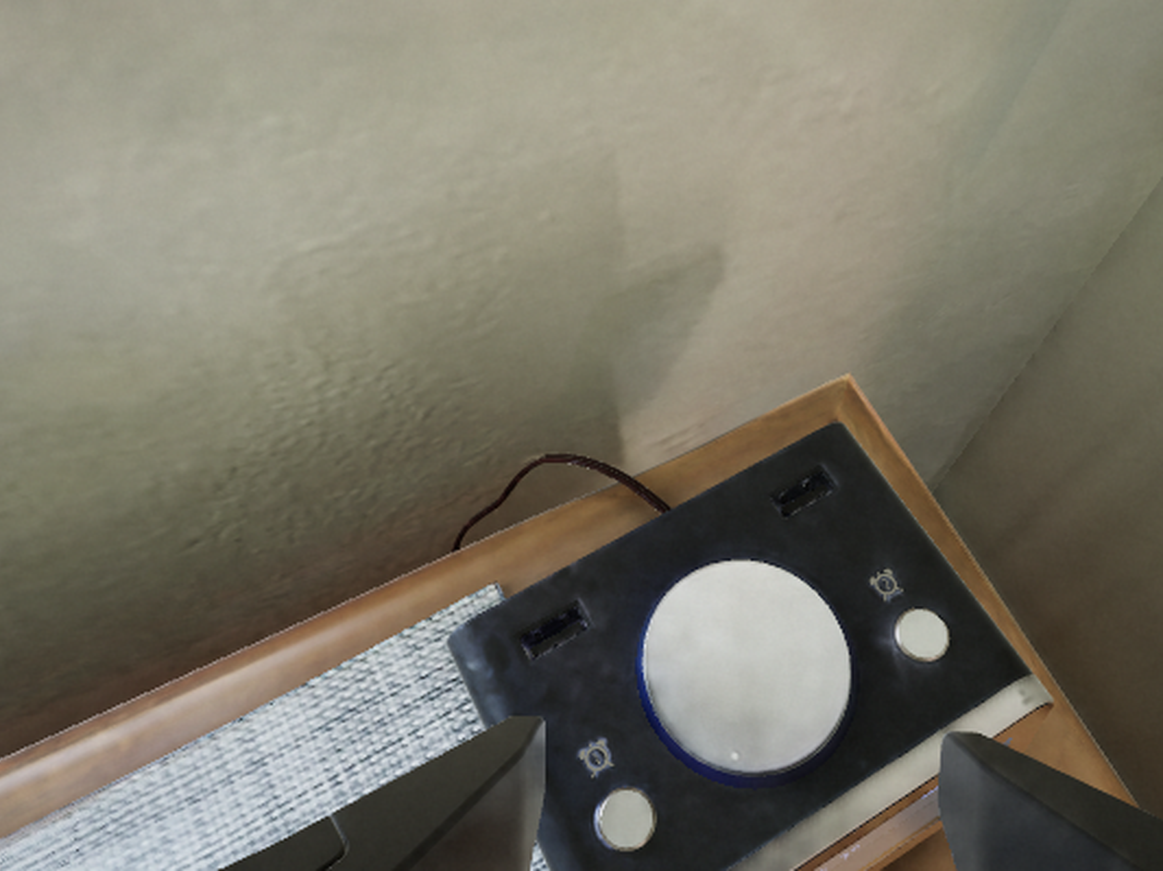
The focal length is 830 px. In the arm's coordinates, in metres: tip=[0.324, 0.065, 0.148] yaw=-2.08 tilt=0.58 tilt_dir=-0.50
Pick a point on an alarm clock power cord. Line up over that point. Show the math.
Alarm clock power cord: at (553, 457)
Where the gripper would land: (720, 790)
Error right in the picture ≈ -0.048 m
Error up in the picture ≈ 0.095 m
Picture right, in the arm's axes = (cos(yaw), sin(yaw)) = (cos(-2.08), sin(-2.08)) = (-0.487, -0.873)
Picture up, in the arm's axes = (-sin(yaw), cos(yaw)) = (0.873, -0.487)
Move = error right * picture right + error up * picture up = -0.048 * (-0.487, -0.873) + 0.095 * (0.873, -0.487) = (0.106, -0.004) m
New position = tip + move = (0.324, 0.065) + (0.106, -0.004) = (0.430, 0.061) m
Distance to move = sqrt(0.106^2 + (-0.004)^2) = 0.106 m
Lined up already (within 0.02 m)? 0.106 >= 0.02, so no
